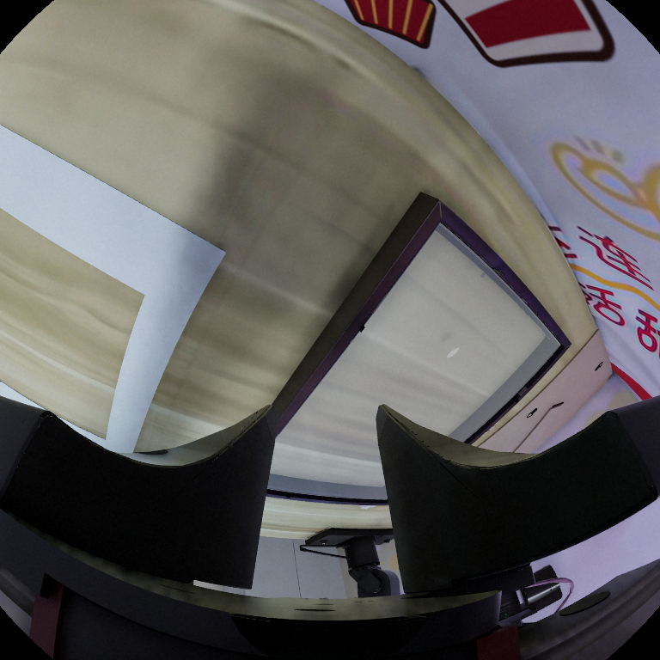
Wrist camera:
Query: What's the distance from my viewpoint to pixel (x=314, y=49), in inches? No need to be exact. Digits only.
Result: 4
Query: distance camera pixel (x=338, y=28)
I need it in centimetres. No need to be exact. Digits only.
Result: 9
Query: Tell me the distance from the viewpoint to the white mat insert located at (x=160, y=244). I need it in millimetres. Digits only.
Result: 145
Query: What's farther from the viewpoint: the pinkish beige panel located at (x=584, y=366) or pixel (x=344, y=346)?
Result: pinkish beige panel located at (x=584, y=366)
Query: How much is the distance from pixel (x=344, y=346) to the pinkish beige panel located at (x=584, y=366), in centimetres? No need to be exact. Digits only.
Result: 37
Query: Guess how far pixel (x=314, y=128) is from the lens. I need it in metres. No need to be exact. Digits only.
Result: 0.13
